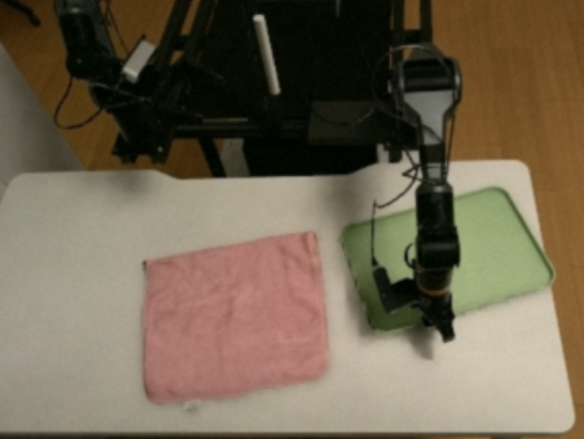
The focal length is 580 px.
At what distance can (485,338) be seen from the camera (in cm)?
100.2

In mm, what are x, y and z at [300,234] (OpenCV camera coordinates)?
(21, 32, 1199)

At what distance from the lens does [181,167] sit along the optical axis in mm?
2475

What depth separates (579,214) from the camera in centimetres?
202.6

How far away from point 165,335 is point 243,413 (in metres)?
0.222

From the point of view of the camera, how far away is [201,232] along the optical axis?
4.130ft

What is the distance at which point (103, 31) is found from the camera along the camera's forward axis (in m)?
1.229

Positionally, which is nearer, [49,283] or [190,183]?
[49,283]

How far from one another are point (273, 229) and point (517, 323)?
53.3 cm

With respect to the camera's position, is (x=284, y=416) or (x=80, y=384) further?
(x=80, y=384)

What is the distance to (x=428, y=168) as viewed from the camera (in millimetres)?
845

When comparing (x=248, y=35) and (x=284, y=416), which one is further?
(x=248, y=35)

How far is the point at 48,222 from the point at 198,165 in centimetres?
115.9

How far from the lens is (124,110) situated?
4.213ft

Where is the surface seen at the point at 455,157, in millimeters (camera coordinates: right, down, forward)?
(659, -247, 2288)

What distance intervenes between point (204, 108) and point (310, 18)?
0.402 metres

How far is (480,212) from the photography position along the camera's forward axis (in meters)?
1.176

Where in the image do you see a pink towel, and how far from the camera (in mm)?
(198, 305), 1128 mm
